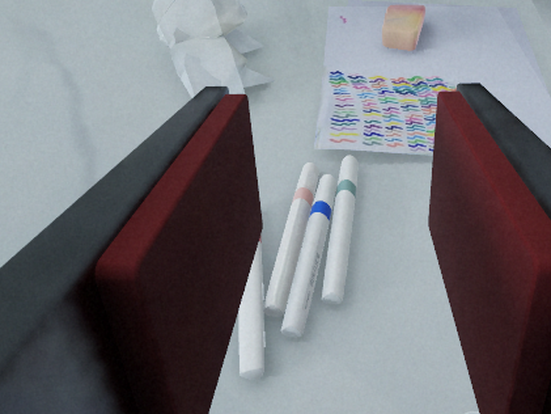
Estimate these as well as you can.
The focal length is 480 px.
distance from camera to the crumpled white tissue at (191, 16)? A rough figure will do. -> Relative to the camera, the crumpled white tissue at (191, 16) sits at a depth of 18 in.
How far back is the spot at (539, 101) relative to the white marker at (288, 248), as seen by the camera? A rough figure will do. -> The extra depth of the spot at (539, 101) over the white marker at (288, 248) is 4 in.
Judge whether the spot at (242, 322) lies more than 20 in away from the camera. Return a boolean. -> false
